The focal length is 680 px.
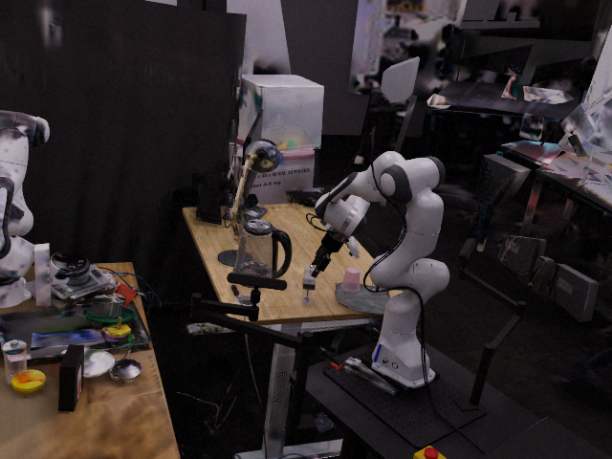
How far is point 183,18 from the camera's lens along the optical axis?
319.9cm

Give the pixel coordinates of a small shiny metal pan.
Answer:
(120, 373)

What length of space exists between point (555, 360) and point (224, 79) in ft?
7.870

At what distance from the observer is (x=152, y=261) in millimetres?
3679

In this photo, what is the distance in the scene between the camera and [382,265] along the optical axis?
2.121 meters

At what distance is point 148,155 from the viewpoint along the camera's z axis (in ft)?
11.222

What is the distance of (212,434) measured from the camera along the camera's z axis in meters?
2.943

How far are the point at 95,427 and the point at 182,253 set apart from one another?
5.972 ft

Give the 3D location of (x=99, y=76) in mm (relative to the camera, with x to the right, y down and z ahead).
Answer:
(-970, -722, 3189)

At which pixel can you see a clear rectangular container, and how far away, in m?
(307, 296), 2.568 m

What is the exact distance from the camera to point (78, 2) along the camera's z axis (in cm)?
302.5

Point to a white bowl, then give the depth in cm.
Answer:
(97, 365), 216.9 cm

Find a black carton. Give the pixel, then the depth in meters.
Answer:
(72, 383), 1.974 meters

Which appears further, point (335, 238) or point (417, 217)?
point (335, 238)

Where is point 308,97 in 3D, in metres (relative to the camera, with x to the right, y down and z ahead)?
(0.013, -0.707, 3.617)

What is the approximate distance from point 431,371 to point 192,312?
82.9 cm

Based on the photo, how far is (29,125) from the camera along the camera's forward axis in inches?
88.60

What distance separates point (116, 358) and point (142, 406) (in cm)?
27.2

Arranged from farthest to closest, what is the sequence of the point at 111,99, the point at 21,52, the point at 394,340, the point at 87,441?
the point at 111,99, the point at 21,52, the point at 394,340, the point at 87,441

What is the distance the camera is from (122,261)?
11.886ft

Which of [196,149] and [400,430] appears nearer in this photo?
[400,430]
